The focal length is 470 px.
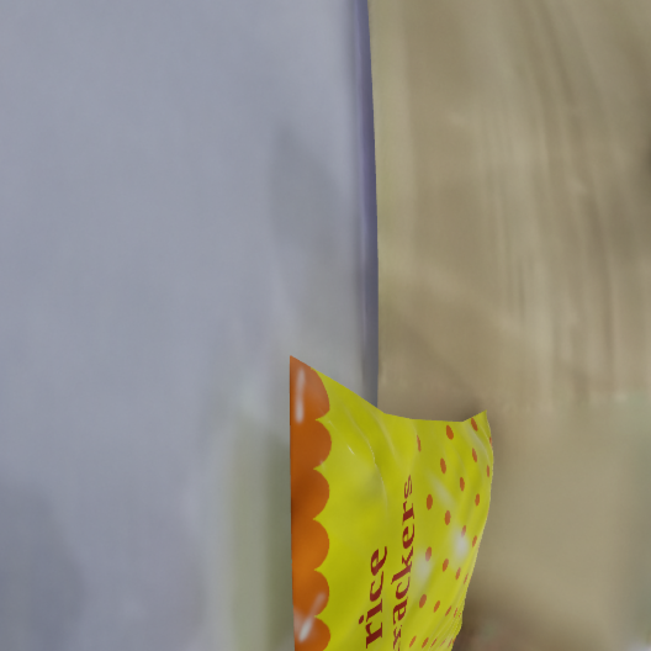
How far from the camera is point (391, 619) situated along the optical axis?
4.06 inches

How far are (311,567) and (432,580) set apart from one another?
0.180ft

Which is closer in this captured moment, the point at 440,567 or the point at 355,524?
the point at 355,524

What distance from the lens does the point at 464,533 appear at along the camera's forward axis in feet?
0.46

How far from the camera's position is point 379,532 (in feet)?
0.33

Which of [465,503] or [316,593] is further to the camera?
[465,503]

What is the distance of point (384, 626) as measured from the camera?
9.8 cm

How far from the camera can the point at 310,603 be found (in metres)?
0.09

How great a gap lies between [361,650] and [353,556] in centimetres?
2.5

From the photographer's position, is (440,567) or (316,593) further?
(440,567)

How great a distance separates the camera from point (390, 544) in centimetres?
10.4

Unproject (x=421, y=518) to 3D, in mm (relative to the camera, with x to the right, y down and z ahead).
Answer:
(27, 52, 120)

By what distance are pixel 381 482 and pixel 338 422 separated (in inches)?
0.72

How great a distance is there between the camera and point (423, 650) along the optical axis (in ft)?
0.42

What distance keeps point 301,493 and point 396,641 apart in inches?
2.20

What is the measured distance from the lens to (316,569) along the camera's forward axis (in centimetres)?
8.8

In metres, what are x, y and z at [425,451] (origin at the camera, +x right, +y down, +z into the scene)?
(0.031, 0.038, 0.137)

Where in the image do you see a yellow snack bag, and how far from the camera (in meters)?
(377, 577), 0.100 meters
